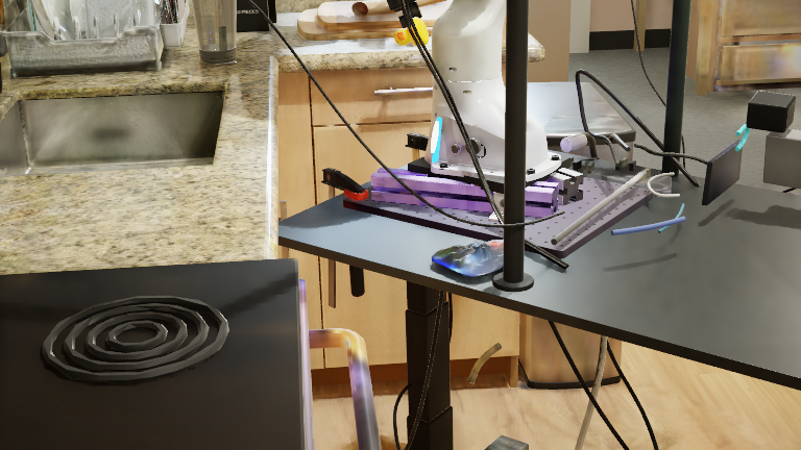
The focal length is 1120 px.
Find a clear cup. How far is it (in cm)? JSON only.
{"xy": [208, 16], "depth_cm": 223.5}
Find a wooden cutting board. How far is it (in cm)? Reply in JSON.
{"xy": [310, 25], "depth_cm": 255.7}
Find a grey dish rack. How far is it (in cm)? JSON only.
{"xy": [135, 48], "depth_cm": 220.2}
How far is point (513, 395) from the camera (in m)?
2.691
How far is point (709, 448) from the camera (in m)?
2.458
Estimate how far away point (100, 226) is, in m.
1.424
